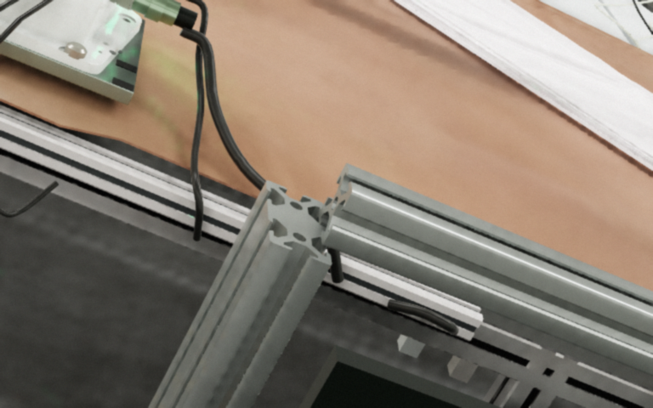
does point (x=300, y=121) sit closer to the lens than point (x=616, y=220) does Yes.
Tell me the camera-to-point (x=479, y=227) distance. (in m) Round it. 0.8 metres.
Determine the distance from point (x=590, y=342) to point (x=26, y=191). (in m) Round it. 1.8 metres.
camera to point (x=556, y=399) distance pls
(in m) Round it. 2.7 metres.
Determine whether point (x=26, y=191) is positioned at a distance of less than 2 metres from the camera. No.
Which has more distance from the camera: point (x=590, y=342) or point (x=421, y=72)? Point (x=421, y=72).
